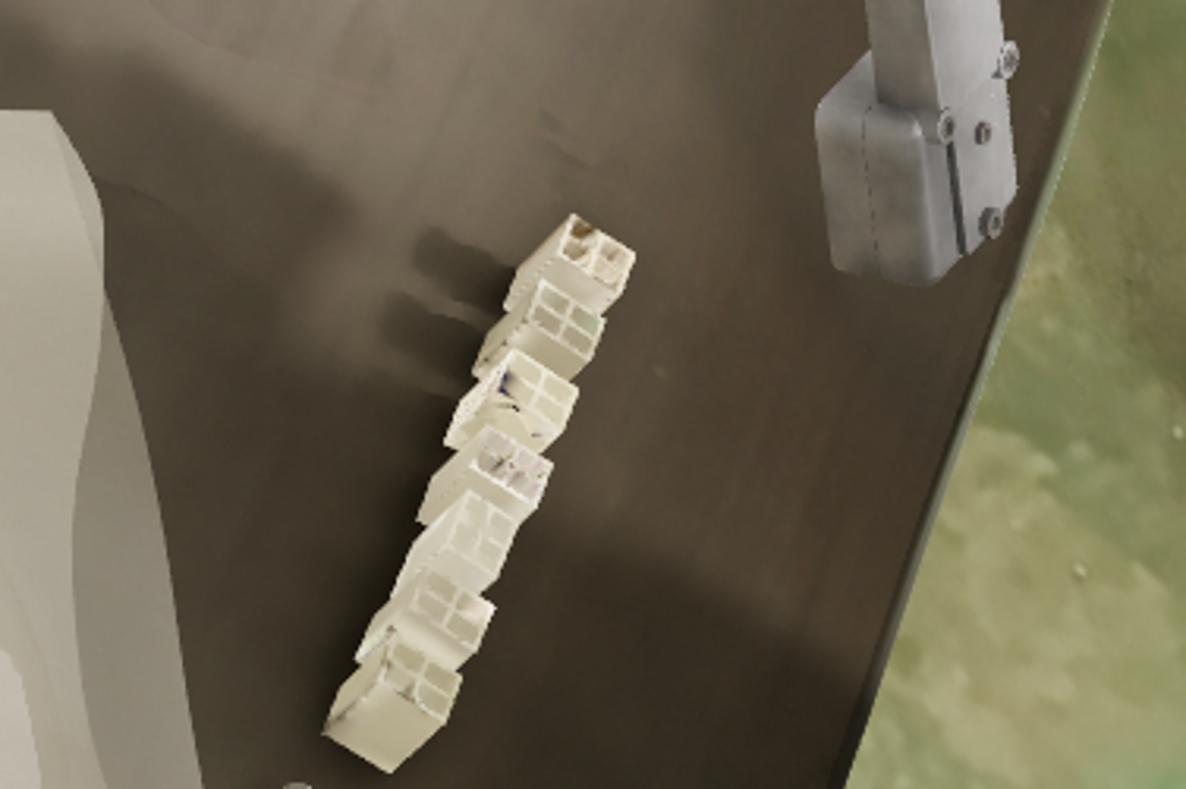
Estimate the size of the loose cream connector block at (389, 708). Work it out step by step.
Real span ≈ 2.7 cm
Edges: (361, 754), (424, 653)
Span in the image = √((424 − 361)² + (754 − 653)²) = 119 px
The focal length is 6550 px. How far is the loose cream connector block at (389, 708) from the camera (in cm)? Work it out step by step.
Distance = focal length × real span / span in the image = 6550 × 2.7 / 119 = 148.6 cm
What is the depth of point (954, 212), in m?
1.39
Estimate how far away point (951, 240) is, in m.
1.40
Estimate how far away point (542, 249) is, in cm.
147.5
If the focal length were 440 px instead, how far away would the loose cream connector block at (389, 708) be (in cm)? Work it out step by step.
Distance = focal length × real span / span in the image = 440 × 2.7 / 119 = 10.0 cm
